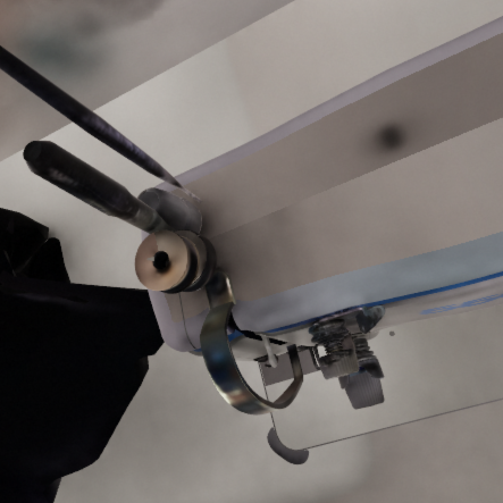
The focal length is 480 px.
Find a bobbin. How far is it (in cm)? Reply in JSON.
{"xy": [158, 279], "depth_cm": 17.4}
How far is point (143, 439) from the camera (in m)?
0.437
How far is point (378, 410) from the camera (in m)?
0.363
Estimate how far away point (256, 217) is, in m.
0.202
